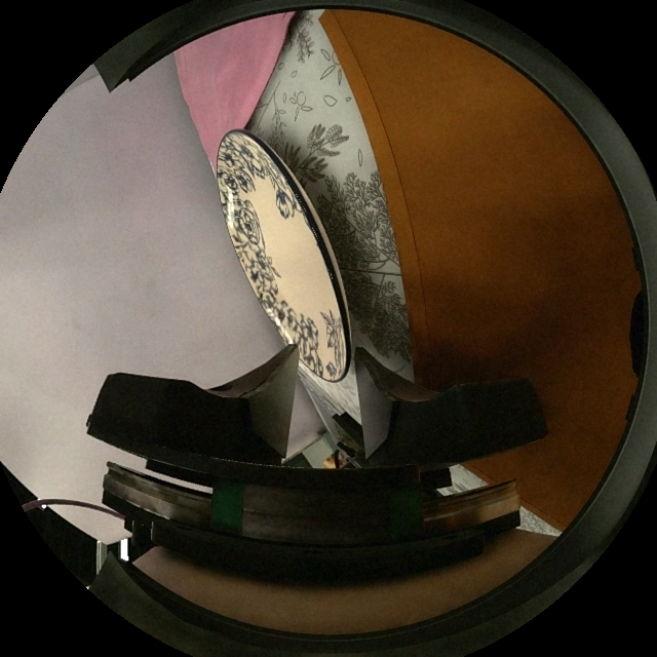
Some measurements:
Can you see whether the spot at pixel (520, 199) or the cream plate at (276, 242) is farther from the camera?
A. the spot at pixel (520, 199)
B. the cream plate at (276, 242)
B.
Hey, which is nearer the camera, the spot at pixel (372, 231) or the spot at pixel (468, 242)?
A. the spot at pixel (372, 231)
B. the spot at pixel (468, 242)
B.
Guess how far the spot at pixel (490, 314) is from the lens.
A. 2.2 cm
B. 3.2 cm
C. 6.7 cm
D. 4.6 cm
C.
